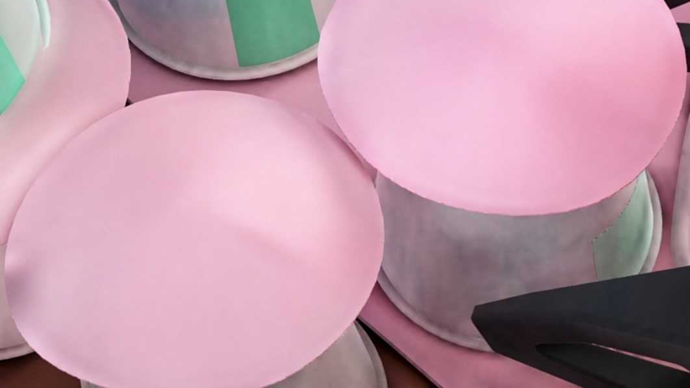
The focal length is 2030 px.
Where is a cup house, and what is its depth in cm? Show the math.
Pixel: (224, 286)
Opposite edges: (8, 239), (384, 239)
Span in the image = 384 - 8 = 376 px
Physical span ~ 7.7 cm
Depth = focal length * physical span / span in the image = 2030 * 7.7 / 376 = 41.6 cm
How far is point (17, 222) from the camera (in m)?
0.415
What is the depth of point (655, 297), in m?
0.392
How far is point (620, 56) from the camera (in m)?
0.421
